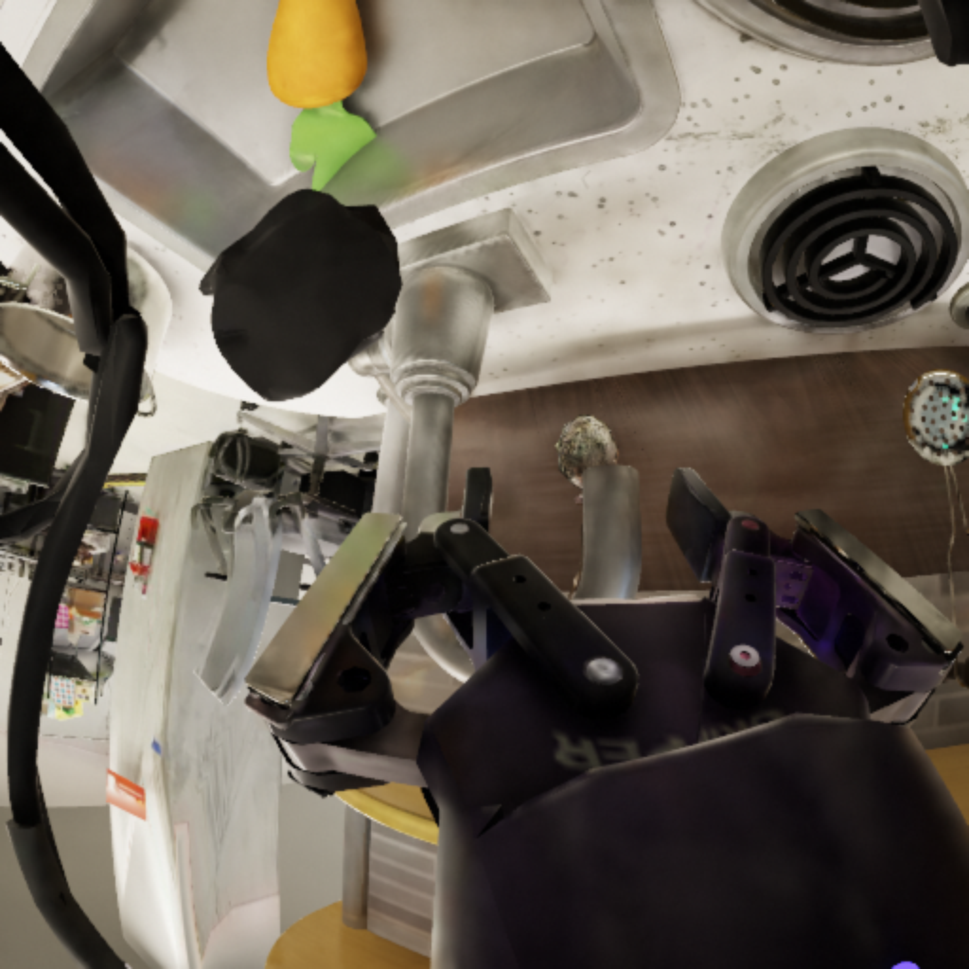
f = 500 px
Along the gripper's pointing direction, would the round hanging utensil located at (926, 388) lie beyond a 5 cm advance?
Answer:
No
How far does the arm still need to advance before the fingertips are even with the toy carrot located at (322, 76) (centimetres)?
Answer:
Projected onto the approach axis, the distance from the fingertips to the toy carrot located at (322, 76) comes to 5.5 cm.
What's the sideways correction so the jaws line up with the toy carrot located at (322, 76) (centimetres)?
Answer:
Centering the tool tip on the toy carrot located at (322, 76) calls for a sideways translation of 10.1 cm left.
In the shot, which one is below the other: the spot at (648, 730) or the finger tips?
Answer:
The spot at (648, 730) appears below the finger tips in the shot.
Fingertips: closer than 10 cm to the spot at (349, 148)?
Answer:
No
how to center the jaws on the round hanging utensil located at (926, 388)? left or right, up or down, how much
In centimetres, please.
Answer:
To center the round hanging utensil located at (926, 388) on the tool axis, the gripper moves 18.0 cm right and 4.0 cm up.
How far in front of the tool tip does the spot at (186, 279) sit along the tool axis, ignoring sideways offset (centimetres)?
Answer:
The axial distance from the jaws to the spot at (186, 279) is 11.6 cm.
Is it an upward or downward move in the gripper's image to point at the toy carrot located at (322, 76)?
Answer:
The gripper, to aim squarely at the toy carrot located at (322, 76), must move in the image up.
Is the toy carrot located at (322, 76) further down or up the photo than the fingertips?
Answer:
In the photo, the toy carrot located at (322, 76) appears further up.
